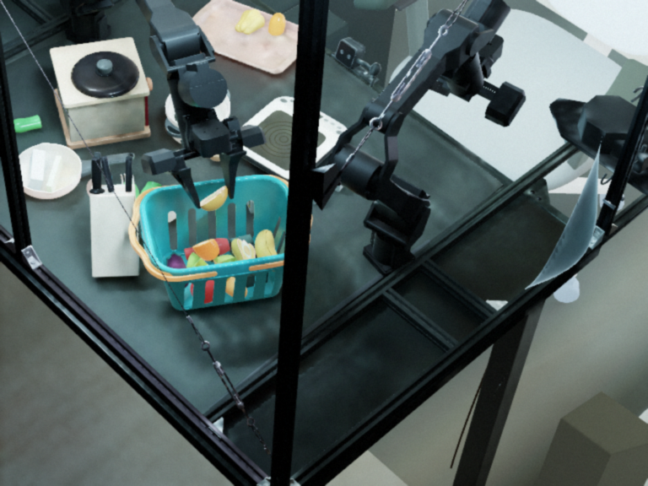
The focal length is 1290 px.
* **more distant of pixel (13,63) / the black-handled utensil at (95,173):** pixel (13,63)
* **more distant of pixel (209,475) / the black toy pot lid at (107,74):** pixel (209,475)
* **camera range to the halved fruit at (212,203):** 6 feet
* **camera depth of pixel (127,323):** 7 feet
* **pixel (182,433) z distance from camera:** 6 feet
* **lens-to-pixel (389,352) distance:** 7 feet
